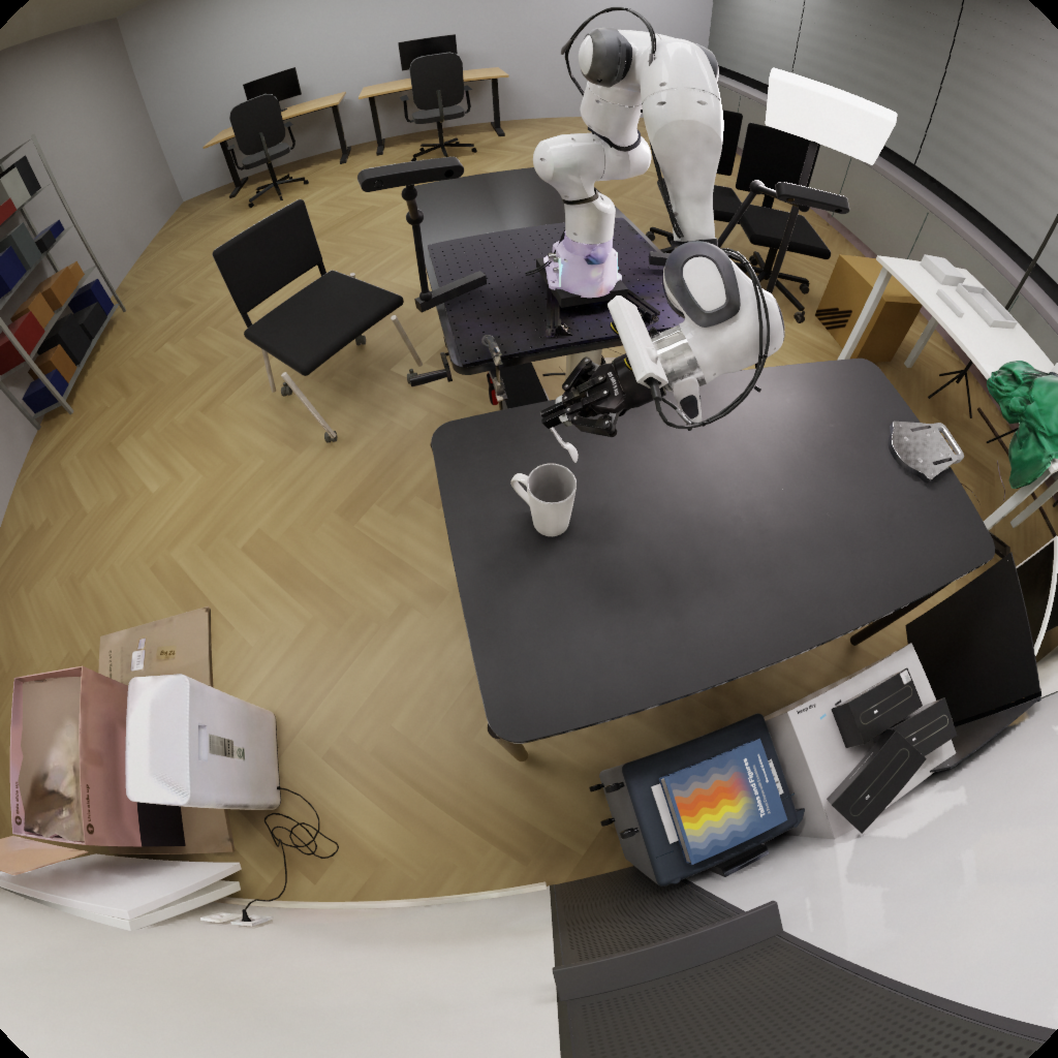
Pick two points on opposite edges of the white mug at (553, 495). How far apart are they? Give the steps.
True size ≈ 9.5 cm
Opposite edges: (530, 509), (576, 483)
Size in pixels = √((576 − 530)² + (509 − 483)²) = 53 px
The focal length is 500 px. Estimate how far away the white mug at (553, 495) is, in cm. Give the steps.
Depth = focal length × true size ÷ size in pixels = 500 × 9.5 ÷ 53 = 89.6 cm
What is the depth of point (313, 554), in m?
1.783
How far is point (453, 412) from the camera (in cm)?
210.6
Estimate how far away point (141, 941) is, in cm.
58.4
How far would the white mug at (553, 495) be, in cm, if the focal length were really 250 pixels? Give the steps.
Depth = focal length × true size ÷ size in pixels = 250 × 9.5 ÷ 53 = 44.8 cm
